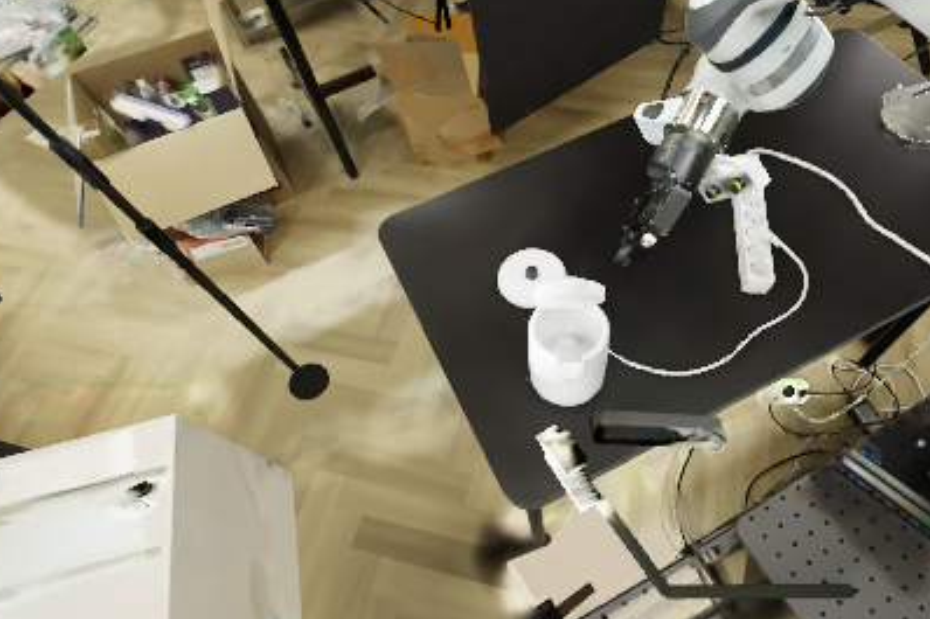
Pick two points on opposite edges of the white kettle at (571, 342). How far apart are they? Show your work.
True size ≈ 12.1 cm
Endpoints: (528, 342), (609, 342)
Size in pixels = 609 - 528 = 81 px
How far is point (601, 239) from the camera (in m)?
1.03
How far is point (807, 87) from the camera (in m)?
0.58
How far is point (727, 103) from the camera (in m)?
0.64
